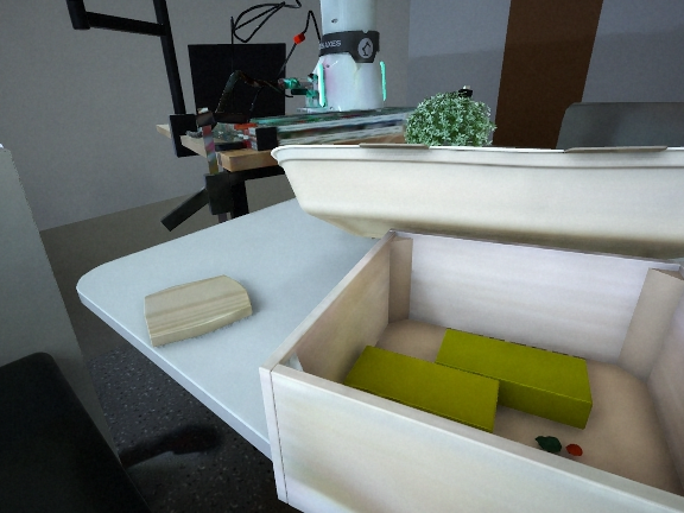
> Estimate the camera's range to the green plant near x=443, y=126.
20 inches
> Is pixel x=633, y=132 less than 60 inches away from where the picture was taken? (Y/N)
Y
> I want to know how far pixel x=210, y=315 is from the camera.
9 inches
